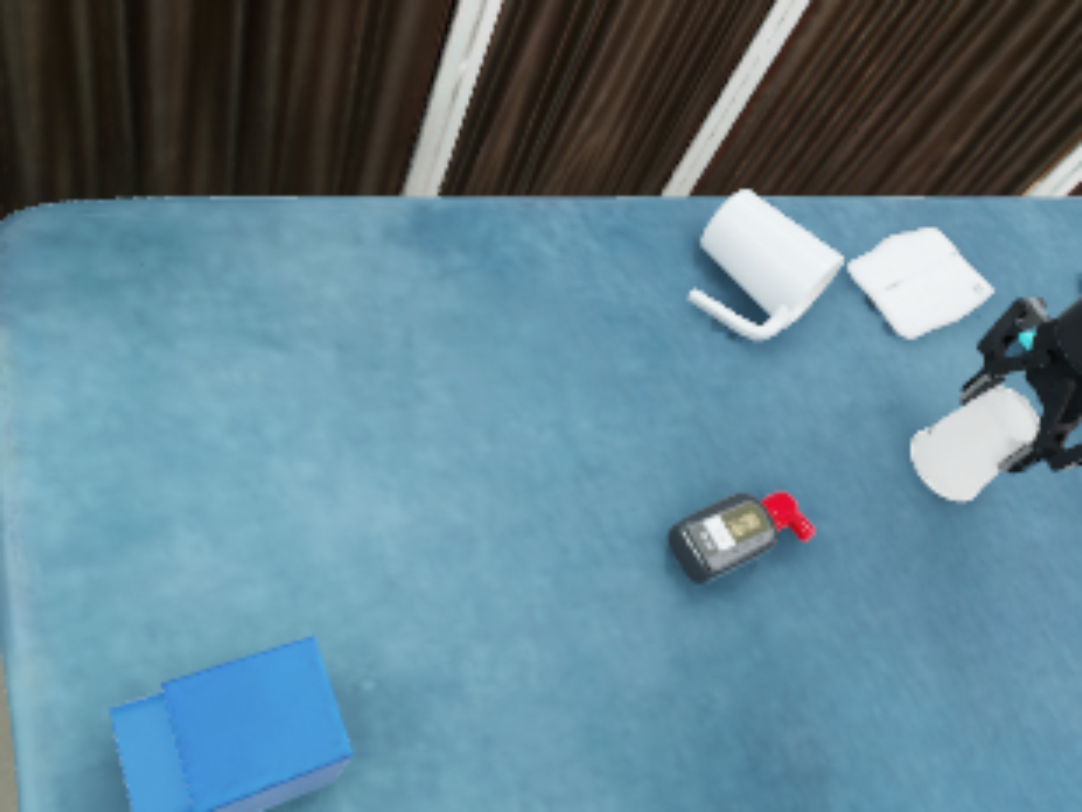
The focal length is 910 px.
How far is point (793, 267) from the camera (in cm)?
78.4
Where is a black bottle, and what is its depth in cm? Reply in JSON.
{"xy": [702, 540], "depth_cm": 64.3}
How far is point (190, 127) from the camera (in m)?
1.134
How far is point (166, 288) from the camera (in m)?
0.622
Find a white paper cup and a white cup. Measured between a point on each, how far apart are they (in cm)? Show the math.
White paper cup: pixel (950, 442), depth ≈ 77.7 cm
White cup: pixel (751, 253), depth ≈ 79.7 cm
Offset in the image plane ≈ 23.4 cm
Depth offset = 79.7 - 77.7 = 2.0 cm
Distance = √(offset in the image plane² + depth offset²) = √(23.4² + 2.0²) = 23.5 cm
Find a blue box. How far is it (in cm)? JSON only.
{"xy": [173, 754], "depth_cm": 42.6}
